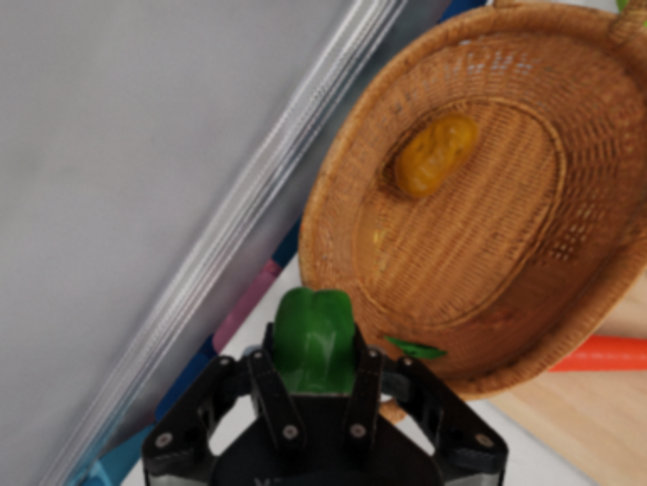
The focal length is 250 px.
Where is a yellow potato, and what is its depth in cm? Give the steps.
Location: (435, 145)
Edge pixels: (417, 135), (454, 171)
Apparent size = √((454 - 417)² + (171 - 135)²) = 52 px
Physical size ≈ 5.6 cm
Depth = focal length · physical size / apparent size = 250 · 5.6 / 52 = 26.9 cm
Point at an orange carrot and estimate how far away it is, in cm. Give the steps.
Location: (630, 355)
Edge pixels: (636, 337), (637, 371)
Apparent size = √((637 - 636)² + (371 - 337)²) = 34 px
Physical size ≈ 2.8 cm
Depth = focal length · physical size / apparent size = 250 · 2.8 / 34 = 20.6 cm
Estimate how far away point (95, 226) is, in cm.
34.4
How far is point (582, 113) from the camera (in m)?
0.24
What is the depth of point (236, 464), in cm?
9.1
